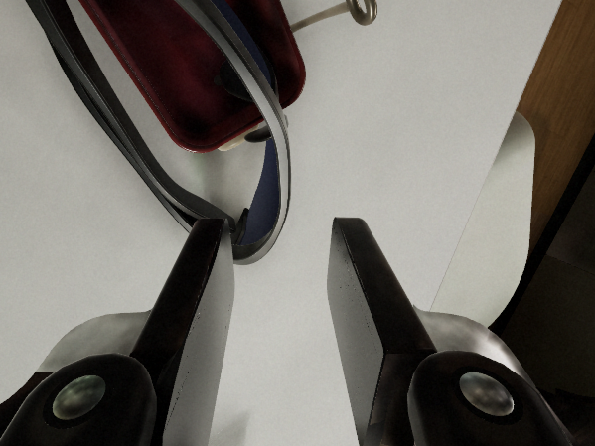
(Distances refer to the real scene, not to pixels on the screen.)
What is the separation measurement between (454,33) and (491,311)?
619 millimetres

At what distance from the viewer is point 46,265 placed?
13.2 cm

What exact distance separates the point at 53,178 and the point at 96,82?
58mm

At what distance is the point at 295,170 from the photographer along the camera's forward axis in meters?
0.166

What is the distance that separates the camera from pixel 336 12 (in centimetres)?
8.8

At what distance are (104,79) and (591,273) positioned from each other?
1.895 meters

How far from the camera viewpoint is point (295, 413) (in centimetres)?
23.7

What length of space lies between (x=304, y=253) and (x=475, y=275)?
514 mm

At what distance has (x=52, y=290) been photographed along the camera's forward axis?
0.448 ft

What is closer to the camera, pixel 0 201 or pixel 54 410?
pixel 54 410

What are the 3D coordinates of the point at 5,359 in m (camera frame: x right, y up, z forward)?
(-0.134, -0.062, 0.138)

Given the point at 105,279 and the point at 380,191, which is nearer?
the point at 105,279

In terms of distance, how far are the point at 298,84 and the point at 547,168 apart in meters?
1.793

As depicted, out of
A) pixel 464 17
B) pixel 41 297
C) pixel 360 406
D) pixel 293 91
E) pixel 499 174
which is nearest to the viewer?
pixel 360 406

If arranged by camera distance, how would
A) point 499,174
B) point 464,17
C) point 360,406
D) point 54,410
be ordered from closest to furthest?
point 54,410 → point 360,406 → point 464,17 → point 499,174

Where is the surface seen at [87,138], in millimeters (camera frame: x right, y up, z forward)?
(-83, 34, 123)

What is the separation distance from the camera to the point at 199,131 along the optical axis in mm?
114

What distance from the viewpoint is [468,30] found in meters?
0.179

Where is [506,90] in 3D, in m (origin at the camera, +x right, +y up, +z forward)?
(0.128, 0.082, 0.207)

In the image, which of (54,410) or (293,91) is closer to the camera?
(54,410)

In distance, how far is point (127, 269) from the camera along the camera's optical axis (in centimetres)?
14.8

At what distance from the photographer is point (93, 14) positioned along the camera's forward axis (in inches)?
3.10

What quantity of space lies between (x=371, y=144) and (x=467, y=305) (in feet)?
1.797
